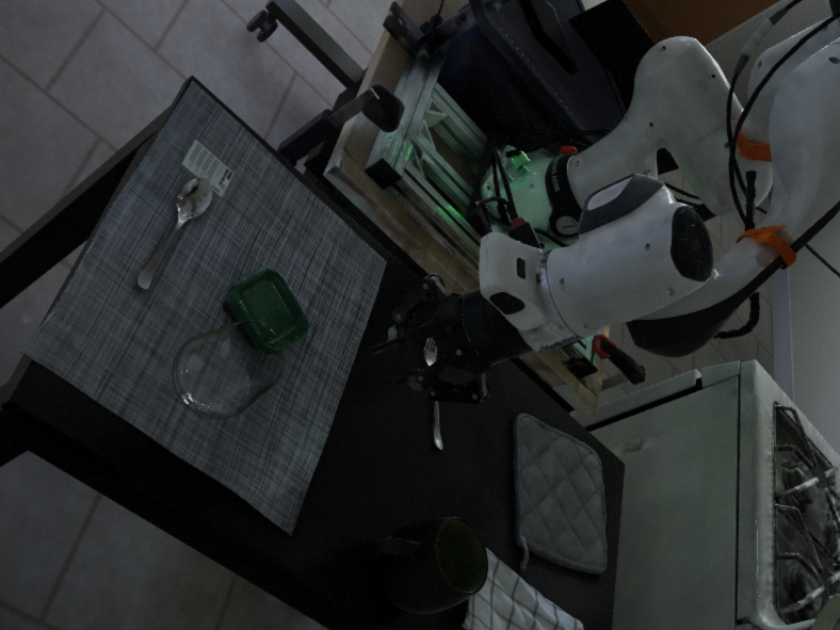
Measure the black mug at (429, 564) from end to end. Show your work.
True size ≈ 12.9 cm
Opposite edges: (379, 590), (481, 539)
Apparent size = √((481 − 379)² + (590 − 539)²) = 114 px
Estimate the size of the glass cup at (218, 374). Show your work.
True size ≈ 11.3 cm
Opposite edges: (174, 389), (284, 353)
Apparent size = √((284 − 174)² + (389 − 353)²) = 116 px
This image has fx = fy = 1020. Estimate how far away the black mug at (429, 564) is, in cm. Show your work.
Depth = focal length × true size / apparent size = 1020 × 12.9 / 114 = 115.4 cm
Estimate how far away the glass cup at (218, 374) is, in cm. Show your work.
Depth = focal length × true size / apparent size = 1020 × 11.3 / 116 = 99.4 cm
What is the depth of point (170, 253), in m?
1.106
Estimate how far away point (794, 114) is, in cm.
97.8
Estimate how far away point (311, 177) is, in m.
2.233
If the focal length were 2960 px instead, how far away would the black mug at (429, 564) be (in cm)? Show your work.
Depth = focal length × true size / apparent size = 2960 × 12.9 / 114 = 334.9 cm
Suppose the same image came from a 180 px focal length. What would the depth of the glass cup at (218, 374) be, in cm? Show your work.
Depth = focal length × true size / apparent size = 180 × 11.3 / 116 = 17.5 cm
